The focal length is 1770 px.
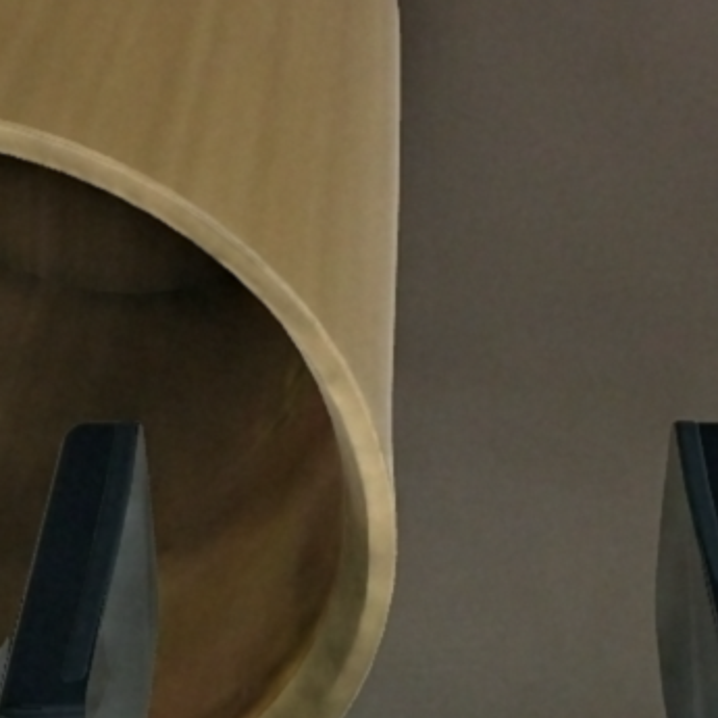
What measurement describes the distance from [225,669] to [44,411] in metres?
0.07

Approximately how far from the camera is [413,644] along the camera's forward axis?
0.32 metres

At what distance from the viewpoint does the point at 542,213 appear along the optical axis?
0.918 feet

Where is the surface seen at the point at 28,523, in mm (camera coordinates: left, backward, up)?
(40, -215, -20)

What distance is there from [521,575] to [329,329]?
18.2cm

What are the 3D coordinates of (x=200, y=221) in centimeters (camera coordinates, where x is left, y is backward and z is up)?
(1.2, -13.3, 1.0)

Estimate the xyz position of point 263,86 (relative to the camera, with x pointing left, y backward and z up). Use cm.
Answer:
(0.9, -16.3, 2.5)

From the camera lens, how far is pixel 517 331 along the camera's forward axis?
29.0 cm

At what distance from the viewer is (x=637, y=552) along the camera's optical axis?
31.2 cm

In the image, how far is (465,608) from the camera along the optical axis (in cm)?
31.9

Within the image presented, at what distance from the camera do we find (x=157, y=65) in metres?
0.15

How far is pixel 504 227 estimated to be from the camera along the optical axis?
281 mm

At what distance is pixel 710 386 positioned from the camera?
295 mm

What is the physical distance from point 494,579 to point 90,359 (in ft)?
0.32

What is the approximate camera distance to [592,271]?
0.934 ft

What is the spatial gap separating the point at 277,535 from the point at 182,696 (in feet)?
0.07
